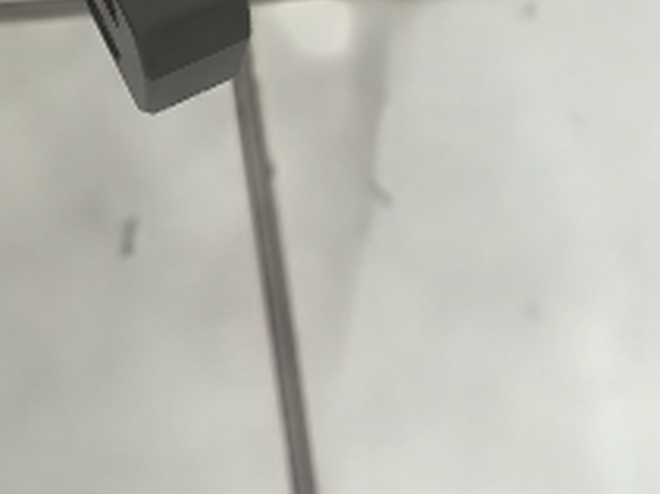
Question: What depth does the camera see the spot at pixel (383, 123) at? Give it in centimeters. No need to be exact. Say it as you would aloud.
Answer: Thirty-four centimetres

Question: please estimate depth for the spot at pixel (430, 217)
Give it in centimeters. No need to be exact. Say it as you would aloud.
Answer: Thirty-four centimetres

Question: Checking: how far is the spot at pixel (129, 264) from the spot at pixel (430, 217)? Give it in centimeters. No need to be exact. Say it as you would aloud.
Answer: Six centimetres

Question: Estimate how far from the lens the spot at pixel (355, 170) is. Give it in centimeters. No need to be exact. Say it as you would aloud.
Answer: Thirty-three centimetres

Question: Depth reading at the spot at pixel (279, 35)? Give it in centimeters. No need to be exact. Say it as you would aloud.
Answer: Thirty-four centimetres

Question: Depth to the spot at pixel (129, 264), please. Give it in centimeters. No need to be exact. Say it as you would aloud.
Answer: Thirty-two centimetres

Question: Distance, the spot at pixel (355, 170) to the spot at pixel (51, 442)? Give it in centimeters. No need to be exact. Say it as you would aloud.
Answer: Eight centimetres

Question: What is the true 3D distance from the spot at pixel (383, 123) to the spot at pixel (51, 89)? Give it in centimeters. No need to be exact. Say it as you would aloud.
Answer: Seven centimetres

